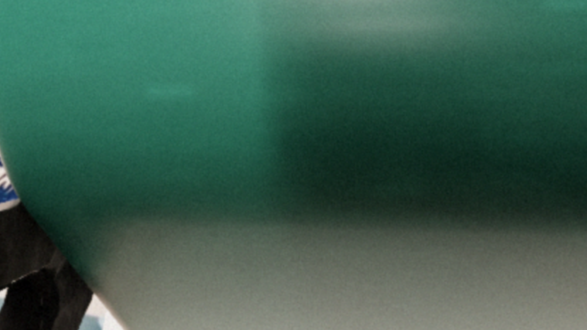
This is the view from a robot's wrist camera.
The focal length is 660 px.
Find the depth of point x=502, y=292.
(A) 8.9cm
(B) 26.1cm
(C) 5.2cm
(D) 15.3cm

A

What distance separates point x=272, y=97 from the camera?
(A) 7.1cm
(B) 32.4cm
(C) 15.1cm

A

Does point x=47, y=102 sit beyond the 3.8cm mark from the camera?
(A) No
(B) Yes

B

